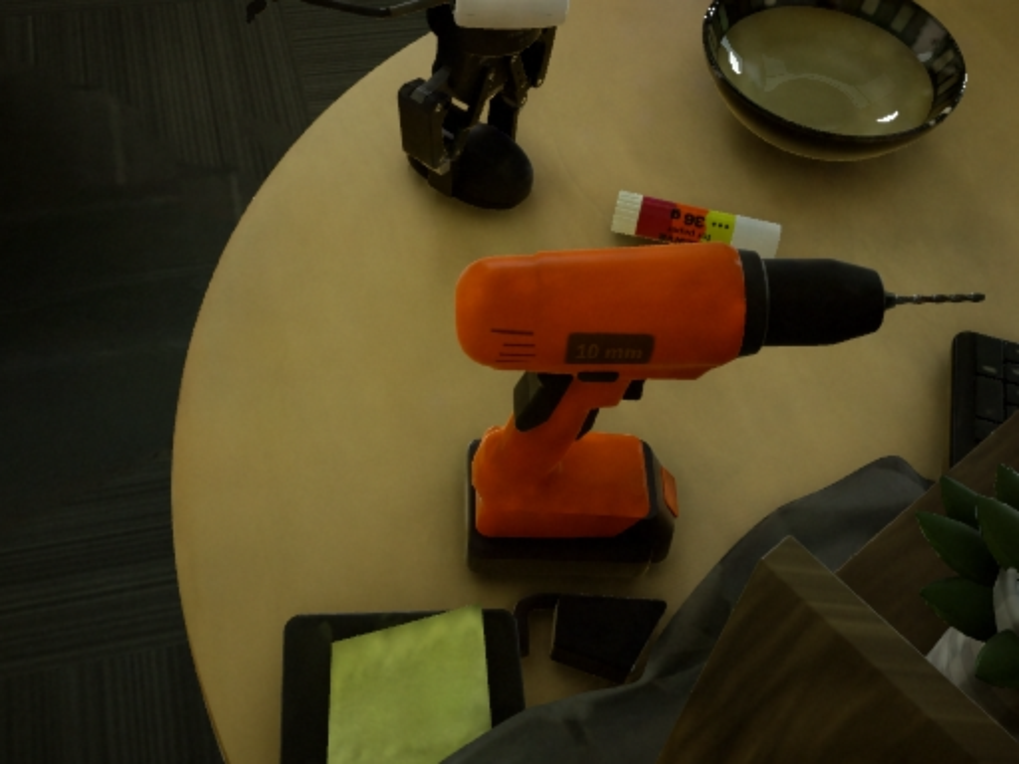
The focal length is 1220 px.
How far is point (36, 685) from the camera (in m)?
1.37
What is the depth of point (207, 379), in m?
0.75
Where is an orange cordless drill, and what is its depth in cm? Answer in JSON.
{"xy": [735, 301], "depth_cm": 53.6}
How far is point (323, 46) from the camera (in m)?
2.10
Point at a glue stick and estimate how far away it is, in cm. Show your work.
Position in the image: (649, 219)
Endpoints: (615, 210), (732, 235)
Size in the image = sqrt((732 - 615)^2 + (235 - 210)^2) = 120 px
Actual size: about 8.2 cm
Depth = focal length * actual size / size in the image = 1220 * 8.2 / 120 = 83.4 cm
